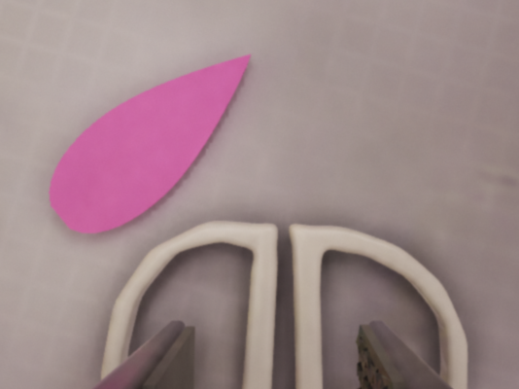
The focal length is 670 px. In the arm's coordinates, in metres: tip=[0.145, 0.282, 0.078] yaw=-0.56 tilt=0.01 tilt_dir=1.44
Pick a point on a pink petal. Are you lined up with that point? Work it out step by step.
Pink petal: pixel (125, 159)
Where the gripper would land: (277, 360)
Offset right in the image ≈ -0.039 m
Offset up in the image ≈ 0.051 m
Image right, in the arm's axes = (cos(yaw), sin(yaw)) = (cos(-0.56), sin(-0.56)) = (0.847, -0.531)
Image up, in the arm's axes = (-sin(yaw), cos(yaw)) = (0.531, 0.847)
Move = offset right * image right + offset up * image up = -0.039 * (0.847, -0.531) + 0.051 * (0.531, 0.847) = (-0.006, 0.064) m
New position = tip + move = (0.145, 0.282) + (-0.006, 0.064) = (0.139, 0.346) m
Distance to move = sqrt((-0.006)^2 + 0.064^2) = 0.064 m
Lined up (within 0.02 m)? 0.064 >= 0.02, so no
